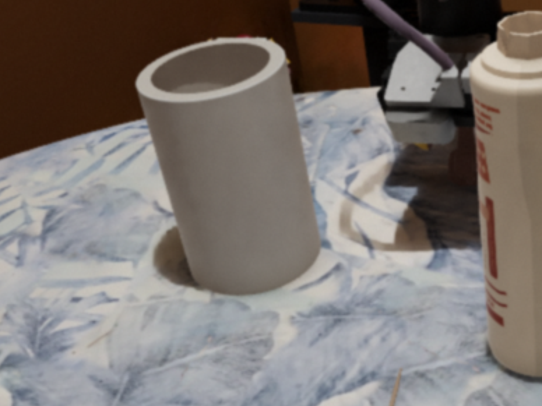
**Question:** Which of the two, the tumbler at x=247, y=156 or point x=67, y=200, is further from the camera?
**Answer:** point x=67, y=200

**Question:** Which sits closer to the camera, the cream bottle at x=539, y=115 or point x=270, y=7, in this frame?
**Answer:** the cream bottle at x=539, y=115

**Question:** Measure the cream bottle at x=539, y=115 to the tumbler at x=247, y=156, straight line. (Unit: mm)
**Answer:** 201 millimetres

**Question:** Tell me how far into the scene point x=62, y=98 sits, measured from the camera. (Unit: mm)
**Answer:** 1391 millimetres

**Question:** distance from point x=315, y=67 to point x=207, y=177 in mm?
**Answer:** 1278 millimetres

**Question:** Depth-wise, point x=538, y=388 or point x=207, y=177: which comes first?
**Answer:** point x=538, y=388

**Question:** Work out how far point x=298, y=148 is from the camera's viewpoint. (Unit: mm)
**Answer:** 550 millimetres

